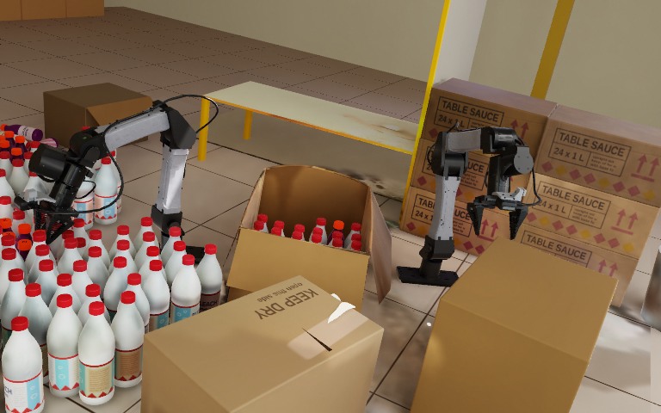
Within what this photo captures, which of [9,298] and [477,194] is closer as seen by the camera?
[9,298]

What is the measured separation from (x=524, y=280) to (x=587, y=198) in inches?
27.98

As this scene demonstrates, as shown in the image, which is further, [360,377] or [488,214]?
[488,214]

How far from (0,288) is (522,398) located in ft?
3.627

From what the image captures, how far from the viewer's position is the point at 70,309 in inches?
47.02

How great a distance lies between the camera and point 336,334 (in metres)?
1.179

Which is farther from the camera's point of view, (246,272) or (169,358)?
(246,272)

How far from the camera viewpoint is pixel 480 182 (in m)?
2.048

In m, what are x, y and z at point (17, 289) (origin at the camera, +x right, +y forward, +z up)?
(-0.638, 1.242, -0.169)

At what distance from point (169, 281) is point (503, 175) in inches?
33.55

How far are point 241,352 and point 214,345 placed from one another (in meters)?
0.050

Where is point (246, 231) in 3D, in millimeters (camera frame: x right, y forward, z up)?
(-212, 1537, -64)

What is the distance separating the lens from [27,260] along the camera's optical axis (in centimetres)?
141.3

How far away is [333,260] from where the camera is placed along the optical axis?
1520 millimetres

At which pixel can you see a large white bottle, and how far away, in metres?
(90,337), 1.181 metres

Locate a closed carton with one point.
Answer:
(527,353)

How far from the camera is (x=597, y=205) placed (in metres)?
1.888

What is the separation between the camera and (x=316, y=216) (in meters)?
1.982

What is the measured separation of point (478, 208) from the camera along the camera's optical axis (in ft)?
5.004
